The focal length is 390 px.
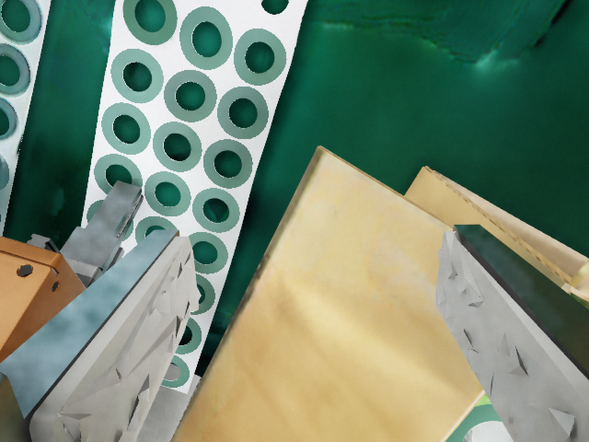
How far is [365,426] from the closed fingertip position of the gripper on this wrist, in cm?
9.7

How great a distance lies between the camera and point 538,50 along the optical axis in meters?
0.23

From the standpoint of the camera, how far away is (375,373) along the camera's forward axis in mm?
138

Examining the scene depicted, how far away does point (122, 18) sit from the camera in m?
0.23

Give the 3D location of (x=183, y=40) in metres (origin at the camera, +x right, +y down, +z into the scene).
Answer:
(-0.066, -0.108, 0.234)

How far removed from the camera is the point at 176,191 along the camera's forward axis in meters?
0.27

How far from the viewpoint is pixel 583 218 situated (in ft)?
0.84

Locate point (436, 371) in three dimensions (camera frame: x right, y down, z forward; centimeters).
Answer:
(4.5, 4.8, 12.4)

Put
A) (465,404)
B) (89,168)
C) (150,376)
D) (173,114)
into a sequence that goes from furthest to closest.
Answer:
(89,168), (173,114), (465,404), (150,376)

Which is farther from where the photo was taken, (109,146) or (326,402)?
(109,146)

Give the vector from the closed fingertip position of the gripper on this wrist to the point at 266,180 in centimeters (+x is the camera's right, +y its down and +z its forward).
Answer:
(-2.2, -3.6, 19.1)

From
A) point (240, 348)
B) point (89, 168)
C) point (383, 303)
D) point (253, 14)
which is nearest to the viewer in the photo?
point (383, 303)

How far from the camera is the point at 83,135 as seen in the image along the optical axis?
259mm

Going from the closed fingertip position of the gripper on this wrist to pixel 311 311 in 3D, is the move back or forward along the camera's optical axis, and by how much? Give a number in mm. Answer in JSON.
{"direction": "forward", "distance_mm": 89}

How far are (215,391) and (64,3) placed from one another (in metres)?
0.24

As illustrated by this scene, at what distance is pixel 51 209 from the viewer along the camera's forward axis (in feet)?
0.91

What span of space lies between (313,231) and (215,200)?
0.12m

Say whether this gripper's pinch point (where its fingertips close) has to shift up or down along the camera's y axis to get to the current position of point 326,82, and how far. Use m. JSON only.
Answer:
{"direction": "up", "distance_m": 0.094}

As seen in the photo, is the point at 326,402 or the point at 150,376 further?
the point at 326,402

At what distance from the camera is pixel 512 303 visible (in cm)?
4.5

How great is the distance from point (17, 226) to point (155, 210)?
0.10m

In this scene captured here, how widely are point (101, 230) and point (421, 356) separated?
0.638 feet

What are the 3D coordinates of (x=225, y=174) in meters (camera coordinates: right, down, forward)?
(-0.046, -0.031, 0.262)

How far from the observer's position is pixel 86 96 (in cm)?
25.1

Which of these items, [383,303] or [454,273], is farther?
[383,303]

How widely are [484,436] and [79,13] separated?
0.29 metres

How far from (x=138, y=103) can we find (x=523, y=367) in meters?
0.25
